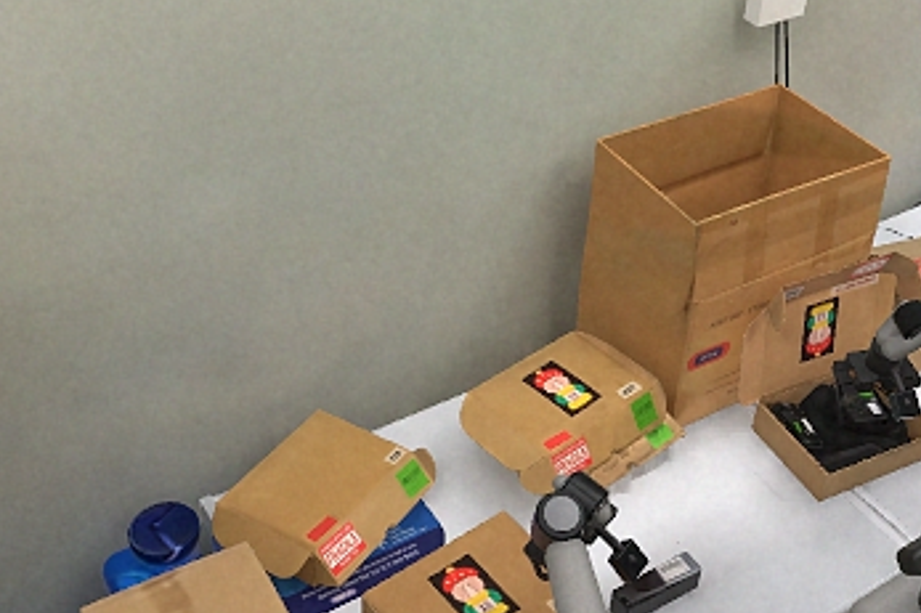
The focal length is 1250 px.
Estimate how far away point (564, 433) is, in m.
2.107
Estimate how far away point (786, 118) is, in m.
2.462
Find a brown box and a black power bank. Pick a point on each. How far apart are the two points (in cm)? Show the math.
Brown box: at (776, 370), depth ≈ 229.6 cm
Black power bank: at (625, 598), depth ≈ 195.6 cm
Difference across the image ≈ 44.2 cm
Depth difference = 229.6 - 195.6 = 34.0 cm
Straight-line distance = √(difference across the image² + depth difference²) = √(44.2² + 34.0²) = 55.8 cm
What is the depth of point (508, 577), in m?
1.862
